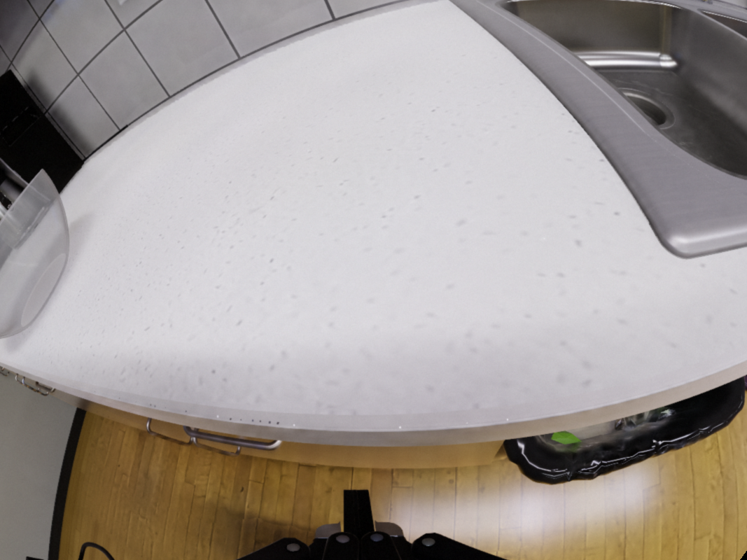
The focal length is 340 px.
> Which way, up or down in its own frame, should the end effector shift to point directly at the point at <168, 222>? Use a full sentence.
For pointing at the point at <168, 222>, the required vertical shift in the gripper frame is up.
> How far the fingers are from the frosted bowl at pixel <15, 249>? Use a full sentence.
The Euclidean distance from the gripper fingertips to the frosted bowl at pixel <15, 249> is 31 centimetres.
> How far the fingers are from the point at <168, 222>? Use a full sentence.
The Euclidean distance from the gripper fingertips to the point at <168, 222> is 21 centimetres.
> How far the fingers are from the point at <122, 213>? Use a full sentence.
The Euclidean distance from the gripper fingertips to the point at <122, 213> is 31 centimetres.
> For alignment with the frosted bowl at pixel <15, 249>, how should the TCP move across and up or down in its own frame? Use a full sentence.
Aligning the claw with the frosted bowl at pixel <15, 249> in the tool frame takes 28 centimetres left and 14 centimetres up.
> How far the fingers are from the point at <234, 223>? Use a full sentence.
The Euclidean distance from the gripper fingertips to the point at <234, 223> is 16 centimetres.
